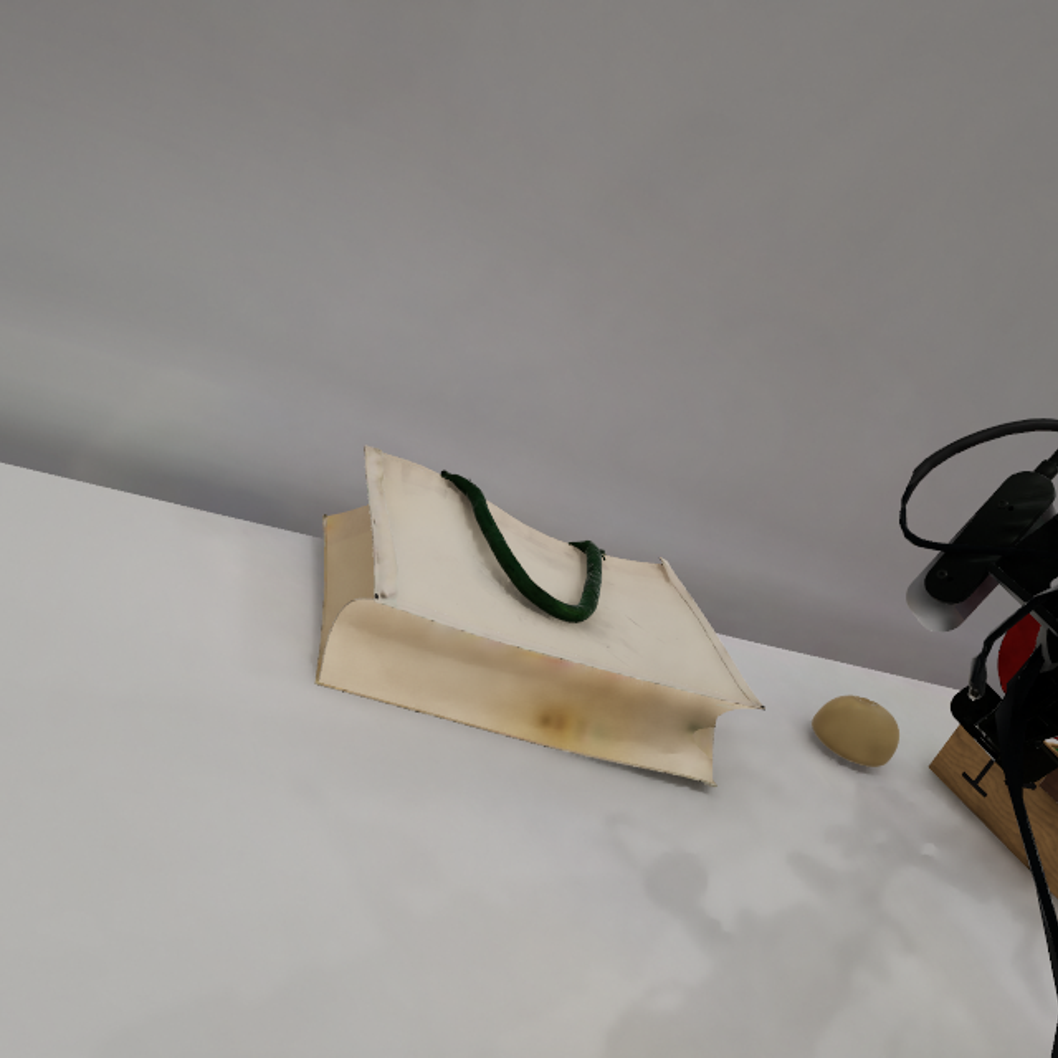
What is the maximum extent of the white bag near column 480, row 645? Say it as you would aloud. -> three hundred forty-four millimetres
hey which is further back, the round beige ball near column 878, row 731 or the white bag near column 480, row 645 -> the round beige ball
